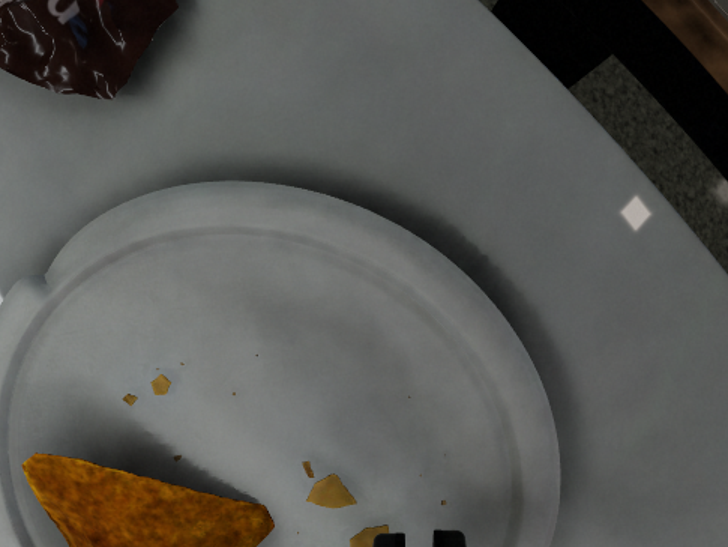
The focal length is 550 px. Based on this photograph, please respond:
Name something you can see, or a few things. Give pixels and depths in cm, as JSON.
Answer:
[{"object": "dark red-brown wrapper", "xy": [45, 21], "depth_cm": 10.9}]

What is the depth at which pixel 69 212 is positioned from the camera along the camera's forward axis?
0.131 m

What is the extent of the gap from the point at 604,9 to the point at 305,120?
8.52 inches

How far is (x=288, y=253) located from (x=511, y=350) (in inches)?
2.16

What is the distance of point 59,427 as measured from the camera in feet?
0.417

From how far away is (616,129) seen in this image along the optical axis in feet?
3.368

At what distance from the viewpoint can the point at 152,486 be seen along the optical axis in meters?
0.122

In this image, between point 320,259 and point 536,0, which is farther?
point 536,0

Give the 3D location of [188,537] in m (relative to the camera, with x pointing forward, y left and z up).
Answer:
(0.121, 0.043, -0.065)

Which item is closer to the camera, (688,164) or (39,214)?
(39,214)

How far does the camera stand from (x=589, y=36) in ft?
1.008

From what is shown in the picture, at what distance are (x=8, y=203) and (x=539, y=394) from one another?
0.477 ft

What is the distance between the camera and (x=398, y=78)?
0.441ft

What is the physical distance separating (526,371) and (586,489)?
48 millimetres

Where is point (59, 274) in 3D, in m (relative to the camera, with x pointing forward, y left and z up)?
(0.119, 0.073, -0.003)

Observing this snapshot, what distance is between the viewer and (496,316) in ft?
0.403

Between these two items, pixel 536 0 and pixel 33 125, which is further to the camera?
pixel 536 0

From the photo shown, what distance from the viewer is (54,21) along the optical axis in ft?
0.362
